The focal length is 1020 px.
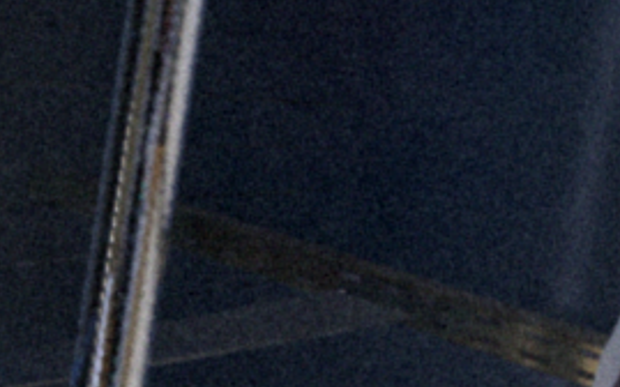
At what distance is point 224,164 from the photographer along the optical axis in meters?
0.721

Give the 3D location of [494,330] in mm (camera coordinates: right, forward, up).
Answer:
(102, 566, -75)

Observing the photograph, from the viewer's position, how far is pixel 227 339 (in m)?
0.498

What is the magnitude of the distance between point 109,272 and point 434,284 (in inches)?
11.99

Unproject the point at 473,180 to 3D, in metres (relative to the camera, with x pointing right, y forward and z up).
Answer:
(0.097, 0.604, 0.007)

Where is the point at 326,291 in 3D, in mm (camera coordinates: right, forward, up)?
(10, 616, -58)

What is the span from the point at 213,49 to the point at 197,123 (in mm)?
54

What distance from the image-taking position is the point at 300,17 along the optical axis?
2.223 feet

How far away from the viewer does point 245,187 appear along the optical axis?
2.330 feet

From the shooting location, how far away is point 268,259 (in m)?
0.659

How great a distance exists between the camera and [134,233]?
340 mm

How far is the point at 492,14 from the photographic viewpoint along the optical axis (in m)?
0.593

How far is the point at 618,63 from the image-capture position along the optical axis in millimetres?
547

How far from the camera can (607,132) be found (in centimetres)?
55.3
